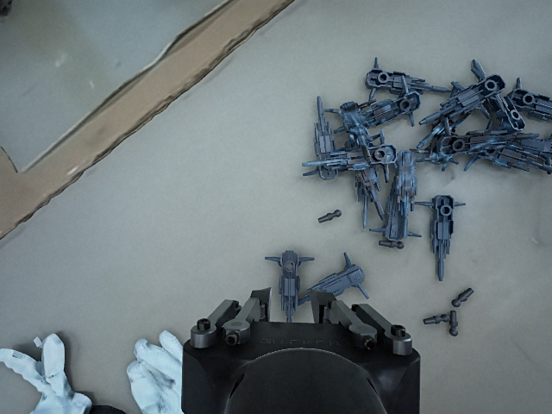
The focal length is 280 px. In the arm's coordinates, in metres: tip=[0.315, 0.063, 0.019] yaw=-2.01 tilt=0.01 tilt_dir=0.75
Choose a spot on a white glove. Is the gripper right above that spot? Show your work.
White glove: pixel (53, 355)
Spot straight below the gripper: (290, 282)
Error right in the picture ≈ -0.218 m
Error up in the picture ≈ -0.074 m
Picture right, in the arm's axes = (cos(yaw), sin(yaw)) = (cos(-2.01), sin(-2.01)) = (-0.425, -0.905)
Picture up, in the arm's axes = (-sin(yaw), cos(yaw)) = (0.905, -0.425)
Move = error right * picture right + error up * picture up = -0.218 * (-0.425, -0.905) + (-0.074) * (0.905, -0.425) = (0.026, 0.229) m
Goal = tip + move = (0.315, 0.063) + (0.026, 0.229) = (0.341, 0.292) m
Length of the move = sqrt(0.026^2 + 0.229^2) = 0.230 m
Lined up (within 0.02 m)? 0.230 >= 0.02, so no
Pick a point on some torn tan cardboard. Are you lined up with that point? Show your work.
Torn tan cardboard: pixel (182, 70)
Spot straight below the gripper: (290, 282)
Error right in the picture ≈ -0.109 m
Error up in the picture ≈ 0.201 m
Picture right, in the arm's axes = (cos(yaw), sin(yaw)) = (cos(-2.01), sin(-2.01)) = (-0.425, -0.905)
Picture up, in the arm's axes = (-sin(yaw), cos(yaw)) = (0.905, -0.425)
Move = error right * picture right + error up * picture up = -0.109 * (-0.425, -0.905) + 0.201 * (0.905, -0.425) = (0.228, 0.013) m
Goal = tip + move = (0.315, 0.063) + (0.228, 0.013) = (0.543, 0.076) m
Length of the move = sqrt(0.228^2 + 0.013^2) = 0.228 m
Lined up (within 0.02 m)? 0.228 >= 0.02, so no
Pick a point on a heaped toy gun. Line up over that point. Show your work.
Heaped toy gun: pixel (509, 154)
Spot straight below the gripper: (290, 282)
Error right in the picture ≈ 0.191 m
Error up in the picture ≈ 0.118 m
Picture right, in the arm's axes = (cos(yaw), sin(yaw)) = (cos(-2.01), sin(-2.01)) = (-0.425, -0.905)
Picture up, in the arm's axes = (-sin(yaw), cos(yaw)) = (0.905, -0.425)
Move = error right * picture right + error up * picture up = 0.191 * (-0.425, -0.905) + 0.118 * (0.905, -0.425) = (0.026, -0.223) m
Goal = tip + move = (0.315, 0.063) + (0.026, -0.223) = (0.341, -0.160) m
Length of the move = sqrt(0.026^2 + (-0.223)^2) = 0.225 m
Lined up before the move (within 0.02 m)? 0.225 >= 0.02, so no
